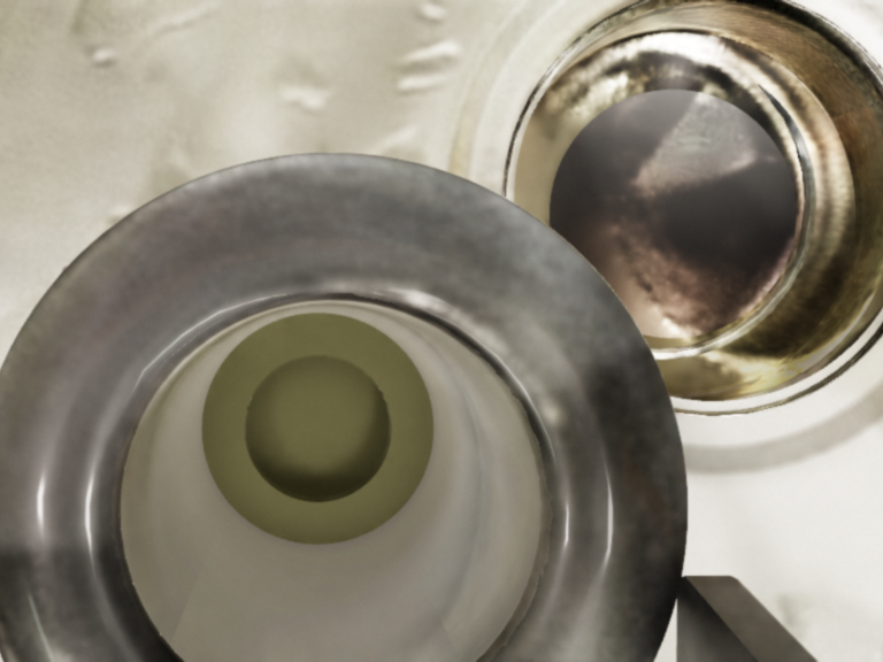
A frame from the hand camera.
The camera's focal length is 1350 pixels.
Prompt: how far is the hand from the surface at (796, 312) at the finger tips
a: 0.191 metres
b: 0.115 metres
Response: a

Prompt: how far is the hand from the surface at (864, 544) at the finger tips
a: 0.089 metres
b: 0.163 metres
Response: b

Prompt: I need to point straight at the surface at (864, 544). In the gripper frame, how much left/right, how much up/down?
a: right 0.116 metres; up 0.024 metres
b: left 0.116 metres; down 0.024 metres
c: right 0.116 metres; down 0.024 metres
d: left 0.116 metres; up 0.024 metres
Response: c

